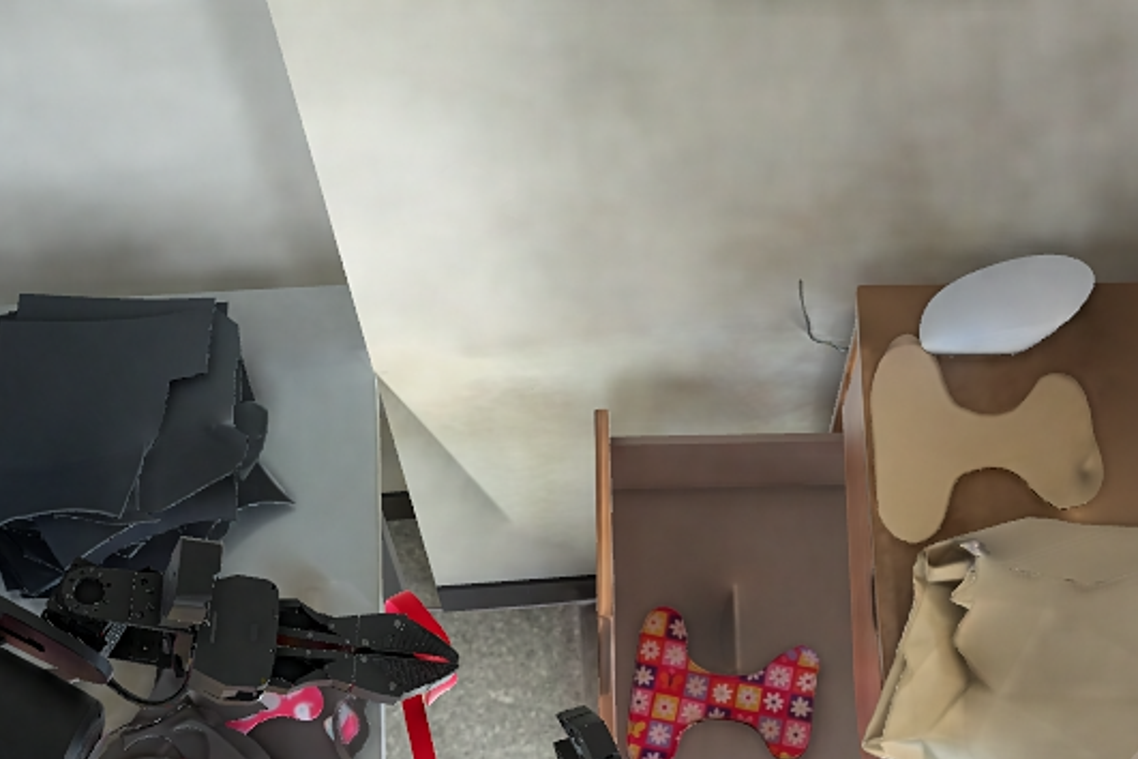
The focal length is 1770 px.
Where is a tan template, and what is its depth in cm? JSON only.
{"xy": [1068, 474], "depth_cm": 159.1}
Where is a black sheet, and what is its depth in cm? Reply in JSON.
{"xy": [106, 417], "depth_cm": 165.2}
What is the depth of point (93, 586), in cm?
120.6
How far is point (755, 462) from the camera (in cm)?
188.2
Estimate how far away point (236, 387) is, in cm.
174.0
